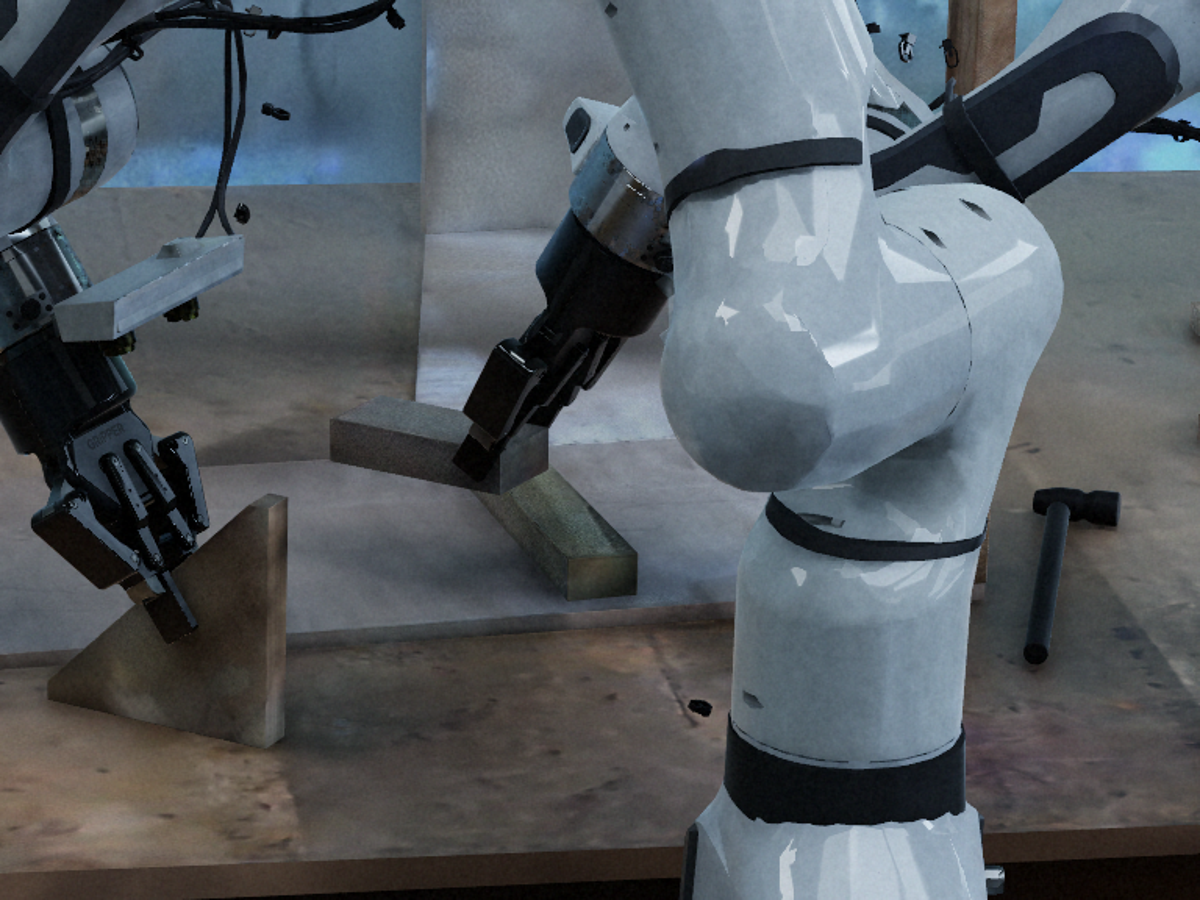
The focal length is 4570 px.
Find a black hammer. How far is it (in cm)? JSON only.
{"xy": [1082, 503], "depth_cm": 285.5}
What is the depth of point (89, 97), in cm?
239.4
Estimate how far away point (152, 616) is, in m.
2.491
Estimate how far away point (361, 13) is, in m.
2.303
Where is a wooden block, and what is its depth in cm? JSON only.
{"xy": [571, 561], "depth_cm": 267.5}
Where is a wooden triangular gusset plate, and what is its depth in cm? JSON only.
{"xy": [217, 666], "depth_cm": 248.9}
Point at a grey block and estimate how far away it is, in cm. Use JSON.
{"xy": [399, 425], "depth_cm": 266.2}
